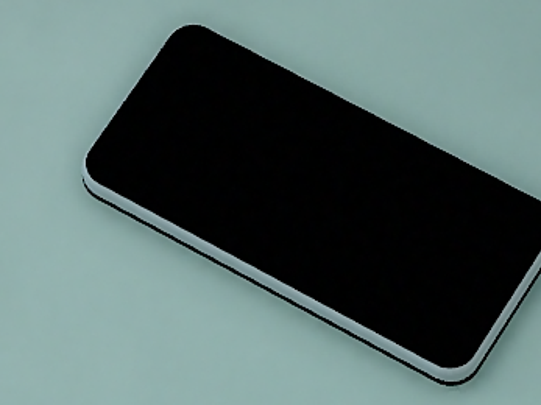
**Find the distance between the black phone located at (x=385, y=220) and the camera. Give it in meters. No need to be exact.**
1.11 m

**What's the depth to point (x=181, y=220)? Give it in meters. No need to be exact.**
1.12 m

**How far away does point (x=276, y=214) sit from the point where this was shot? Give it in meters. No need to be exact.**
1.12 m

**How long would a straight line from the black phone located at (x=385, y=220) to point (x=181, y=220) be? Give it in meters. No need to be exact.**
0.07 m

